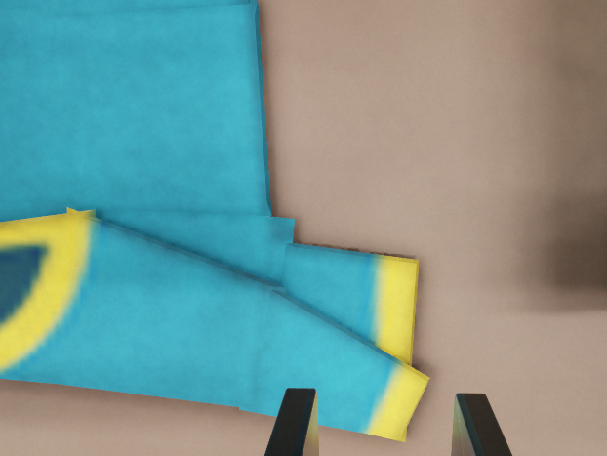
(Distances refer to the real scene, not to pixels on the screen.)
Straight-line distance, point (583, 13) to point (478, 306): 4.8 inches.
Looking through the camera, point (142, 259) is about 8.9 inches away.
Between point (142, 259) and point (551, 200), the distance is 6.5 inches.
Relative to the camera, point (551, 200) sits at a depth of 8.2 inches.
